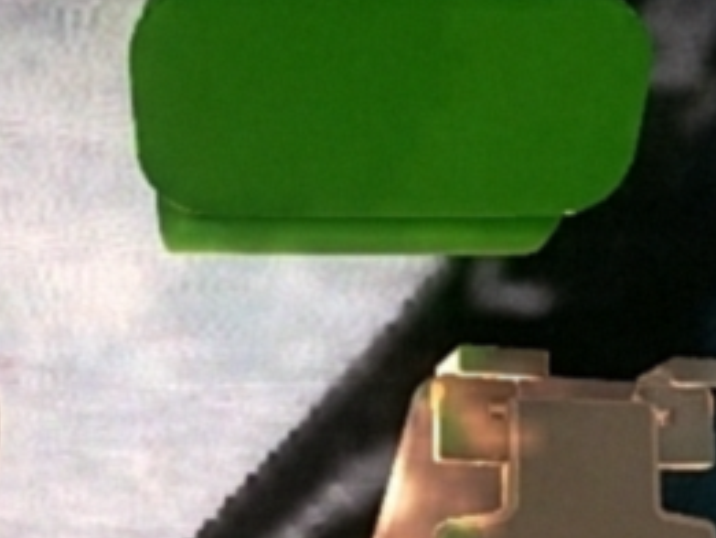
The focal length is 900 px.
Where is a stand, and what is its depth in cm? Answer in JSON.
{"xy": [497, 484], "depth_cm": 21.0}
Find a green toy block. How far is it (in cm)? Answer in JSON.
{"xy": [514, 94], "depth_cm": 10.2}
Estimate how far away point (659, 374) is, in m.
0.180
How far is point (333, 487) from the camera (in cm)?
22.1
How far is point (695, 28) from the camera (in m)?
0.157
